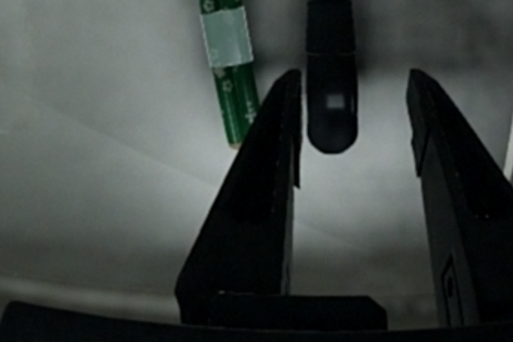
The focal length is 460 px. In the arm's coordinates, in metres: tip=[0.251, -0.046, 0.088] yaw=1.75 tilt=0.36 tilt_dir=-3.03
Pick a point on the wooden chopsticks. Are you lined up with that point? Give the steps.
Wooden chopsticks: at (226, 57)
Going straight down, the gripper lands at: (346, 68)
Offset right in the picture ≈ -0.039 m
Offset up in the picture ≈ 0.004 m
Picture right, in the arm's axes = (cos(yaw), sin(yaw)) = (cos(1.75), sin(1.75)) = (-0.178, 0.984)
Picture up, in the arm's axes = (-sin(yaw), cos(yaw)) = (-0.984, -0.178)
Move = offset right × picture right + offset up × picture up = -0.039 × (-0.178, 0.984) + 0.004 × (-0.984, -0.178) = (0.003, -0.039) m
Target = tip + move = (0.251, -0.046) + (0.003, -0.039) = (0.254, -0.085) m
Distance to move = √(0.003² + (-0.039)²) = 0.039 m
Lined up (within 0.02 m)? 0.039 ≥ 0.02, so no
